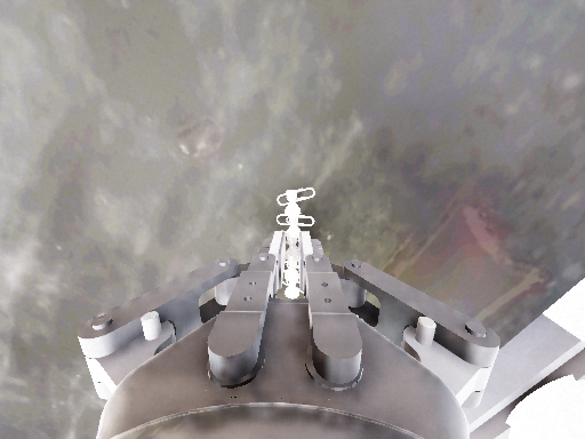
Report the depth value at pixel (353, 226). Answer in a sentence. I'd estimate 182 mm.
Say the depth of pixel (105, 286). Answer in a sentence. It's 202 mm away.
Estimate the camera's range to pixel (390, 287). Tell me briefly. Depth: 91 mm.
How far is pixel (272, 124) to pixel (353, 226)? Tell me briefly. Estimated: 98 mm.
How far does pixel (272, 124) lie from the point of view of this shot? Answer in a sentence. I'd estimate 160 mm.
how far between pixel (105, 286) and pixel (202, 165)
Answer in a sentence. I get 144 mm.
distance from camera to pixel (401, 165)? Answer in a sentence. Its depth is about 167 mm.
What depth does the camera see pixel (3, 242) at? Tell me briefly. Somewhere near 191 mm.
